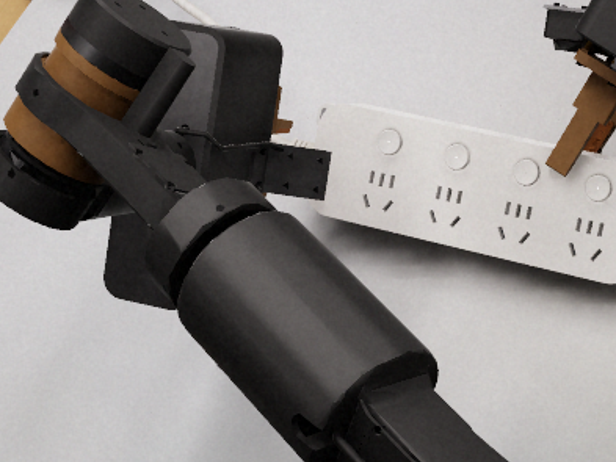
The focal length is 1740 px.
Checking: how far is point <571, 436> from my camera right now (mm)?
918 millimeters

Quick check: how far is point <292, 7> from point <339, 440> (mm)?
621 millimeters

Of point <105, 204> and point <300, 365>, which lies nearer to the camera?
point <300, 365>

quick q: point <104, 113> under 1100 millimeters from the cam? Answer yes or no.
yes

Taking 470 millimeters as the threshold, is point <339, 440> beyond it from the camera? Answer yes or no.
yes

Quick one: depth of point <30, 323> (mm)?
1029 millimeters

